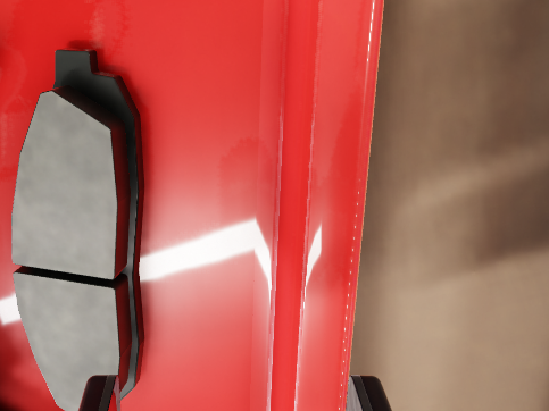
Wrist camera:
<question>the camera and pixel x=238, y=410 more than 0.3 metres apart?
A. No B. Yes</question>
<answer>A. No</answer>
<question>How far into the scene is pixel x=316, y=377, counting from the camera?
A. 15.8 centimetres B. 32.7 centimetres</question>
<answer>A. 15.8 centimetres</answer>
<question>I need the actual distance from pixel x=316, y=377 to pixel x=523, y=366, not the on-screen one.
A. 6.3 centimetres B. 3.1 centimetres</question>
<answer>A. 6.3 centimetres</answer>
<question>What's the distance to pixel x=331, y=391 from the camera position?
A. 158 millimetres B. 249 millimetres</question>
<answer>A. 158 millimetres</answer>
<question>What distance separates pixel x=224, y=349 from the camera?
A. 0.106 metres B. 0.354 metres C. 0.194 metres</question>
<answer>C. 0.194 metres</answer>
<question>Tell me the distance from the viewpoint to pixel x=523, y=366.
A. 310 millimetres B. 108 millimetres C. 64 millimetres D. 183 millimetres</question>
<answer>D. 183 millimetres</answer>
